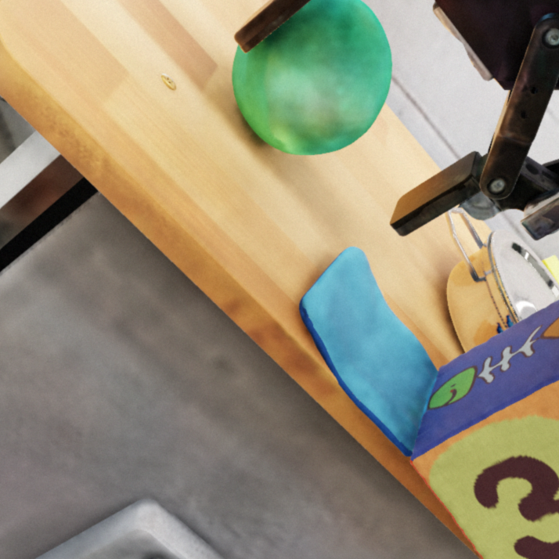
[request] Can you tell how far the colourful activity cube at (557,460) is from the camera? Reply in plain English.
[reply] In camera coordinates, the colourful activity cube at (557,460) has a depth of 29 centimetres.
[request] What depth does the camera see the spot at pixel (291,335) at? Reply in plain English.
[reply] The spot at pixel (291,335) is at a depth of 31 centimetres.
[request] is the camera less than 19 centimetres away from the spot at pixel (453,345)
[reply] no
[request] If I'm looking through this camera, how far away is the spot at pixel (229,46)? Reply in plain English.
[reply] From the lens, the spot at pixel (229,46) is about 39 centimetres away.
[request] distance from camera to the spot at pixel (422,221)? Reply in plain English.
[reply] In this image, the depth of the spot at pixel (422,221) is roughly 34 centimetres.
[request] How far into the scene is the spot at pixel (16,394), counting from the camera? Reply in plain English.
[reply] In this image, the depth of the spot at pixel (16,394) is roughly 36 centimetres.
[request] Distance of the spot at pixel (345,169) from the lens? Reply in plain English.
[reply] Relative to the camera, the spot at pixel (345,169) sits at a depth of 42 centimetres.
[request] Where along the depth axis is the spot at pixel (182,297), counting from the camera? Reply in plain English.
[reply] In this image, the depth of the spot at pixel (182,297) is roughly 32 centimetres.
